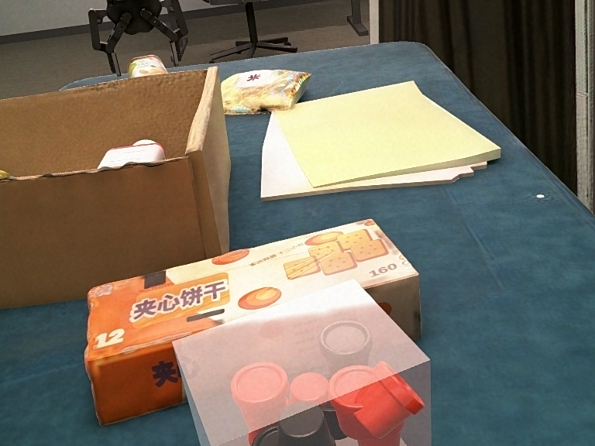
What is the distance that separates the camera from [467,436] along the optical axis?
1.149 ft

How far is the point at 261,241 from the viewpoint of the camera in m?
0.571

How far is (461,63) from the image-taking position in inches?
52.48

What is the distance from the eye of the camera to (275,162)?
2.356ft

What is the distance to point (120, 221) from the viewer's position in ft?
1.582

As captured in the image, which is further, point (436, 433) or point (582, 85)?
point (582, 85)

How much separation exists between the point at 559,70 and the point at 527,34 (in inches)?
4.11

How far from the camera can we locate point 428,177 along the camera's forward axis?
63.8 cm

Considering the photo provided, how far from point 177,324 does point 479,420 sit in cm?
19.3

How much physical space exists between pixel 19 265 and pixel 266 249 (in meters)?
0.209

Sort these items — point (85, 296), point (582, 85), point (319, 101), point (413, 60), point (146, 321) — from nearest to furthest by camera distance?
point (146, 321) < point (85, 296) < point (319, 101) < point (413, 60) < point (582, 85)

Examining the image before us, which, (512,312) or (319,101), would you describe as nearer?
(512,312)

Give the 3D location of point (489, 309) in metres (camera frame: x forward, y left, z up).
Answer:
(0.447, -0.141, -0.063)

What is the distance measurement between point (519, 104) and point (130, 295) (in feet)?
3.770

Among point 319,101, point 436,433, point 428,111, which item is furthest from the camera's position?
point 319,101

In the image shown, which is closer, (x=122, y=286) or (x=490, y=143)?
(x=122, y=286)

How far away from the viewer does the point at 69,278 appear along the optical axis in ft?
1.667

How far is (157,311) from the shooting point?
40.1cm

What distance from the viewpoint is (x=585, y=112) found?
4.257ft

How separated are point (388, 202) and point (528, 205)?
0.432 ft

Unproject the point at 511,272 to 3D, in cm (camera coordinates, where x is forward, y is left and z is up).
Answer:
(48.4, -17.0, -3.9)

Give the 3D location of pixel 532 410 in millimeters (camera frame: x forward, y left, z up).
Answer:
(361, -139, -111)

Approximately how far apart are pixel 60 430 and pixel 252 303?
147 millimetres
